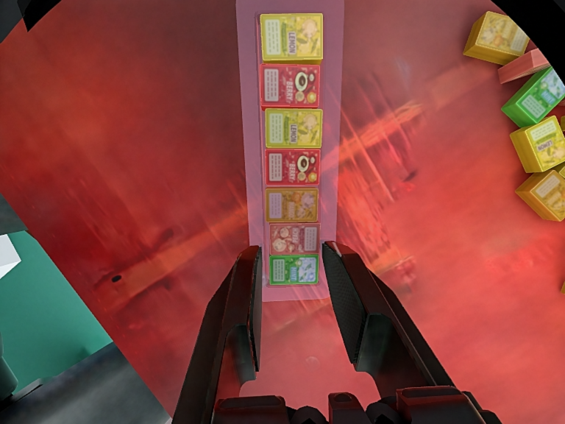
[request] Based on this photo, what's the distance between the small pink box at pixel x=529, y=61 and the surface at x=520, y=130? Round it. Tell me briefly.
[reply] Roughly 0.03 m in a straight line.
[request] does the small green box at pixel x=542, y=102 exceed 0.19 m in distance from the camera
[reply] no
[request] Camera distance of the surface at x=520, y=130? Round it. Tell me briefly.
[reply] The camera is 0.11 m from the surface at x=520, y=130.
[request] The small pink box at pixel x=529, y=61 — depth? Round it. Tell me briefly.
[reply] Estimated at 0.10 m.
